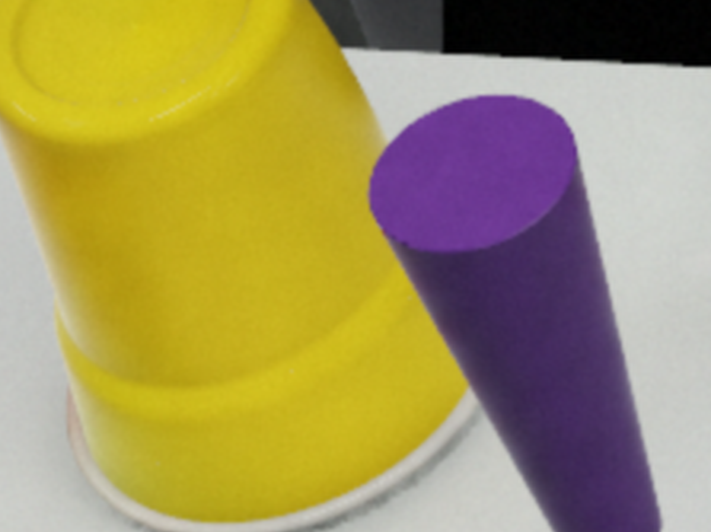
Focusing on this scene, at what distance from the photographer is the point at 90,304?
123.4cm

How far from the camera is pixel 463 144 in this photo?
3.096ft

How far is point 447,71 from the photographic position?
4.320ft

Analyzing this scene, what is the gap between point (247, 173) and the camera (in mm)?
1213

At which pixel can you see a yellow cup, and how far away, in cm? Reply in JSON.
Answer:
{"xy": [224, 272], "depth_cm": 122.2}

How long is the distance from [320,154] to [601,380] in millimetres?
270

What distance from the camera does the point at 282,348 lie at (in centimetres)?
123.5

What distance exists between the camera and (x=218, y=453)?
48.98 inches

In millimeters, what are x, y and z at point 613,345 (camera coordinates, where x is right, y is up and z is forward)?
(31, -10, 957)

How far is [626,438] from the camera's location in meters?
0.97

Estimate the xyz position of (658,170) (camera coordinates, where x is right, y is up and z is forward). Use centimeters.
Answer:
(5.0, 1.6, 128.7)

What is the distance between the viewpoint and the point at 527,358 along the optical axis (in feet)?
3.11
